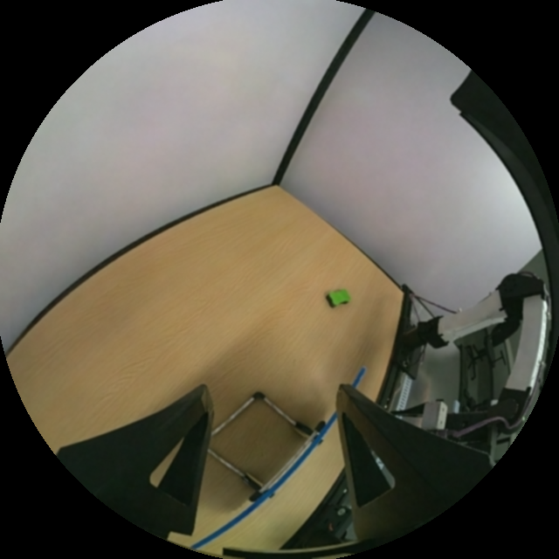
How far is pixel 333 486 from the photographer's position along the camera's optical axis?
0.235m

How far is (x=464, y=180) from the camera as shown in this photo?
389 mm

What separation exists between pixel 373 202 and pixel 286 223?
348mm

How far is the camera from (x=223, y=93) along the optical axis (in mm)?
287

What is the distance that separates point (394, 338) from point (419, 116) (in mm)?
746

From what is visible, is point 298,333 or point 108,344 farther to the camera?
point 298,333

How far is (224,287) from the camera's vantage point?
0.425m

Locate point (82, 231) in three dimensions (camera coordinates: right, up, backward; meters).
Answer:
(-0.408, 0.100, -0.251)

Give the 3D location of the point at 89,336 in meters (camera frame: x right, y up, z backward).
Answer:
(-0.373, -0.112, -0.244)

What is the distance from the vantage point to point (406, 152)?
0.470m

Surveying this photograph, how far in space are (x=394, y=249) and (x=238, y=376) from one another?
72.0 cm

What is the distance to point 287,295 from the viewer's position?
1.560ft

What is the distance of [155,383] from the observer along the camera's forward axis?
26.3cm

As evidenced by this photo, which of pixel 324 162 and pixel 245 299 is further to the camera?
pixel 324 162

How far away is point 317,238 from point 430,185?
0.464 meters

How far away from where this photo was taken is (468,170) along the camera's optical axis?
0.360m

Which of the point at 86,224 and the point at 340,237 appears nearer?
the point at 86,224

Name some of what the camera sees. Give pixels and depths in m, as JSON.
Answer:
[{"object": "whiteboard stand", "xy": [258, 488], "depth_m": 0.189}]
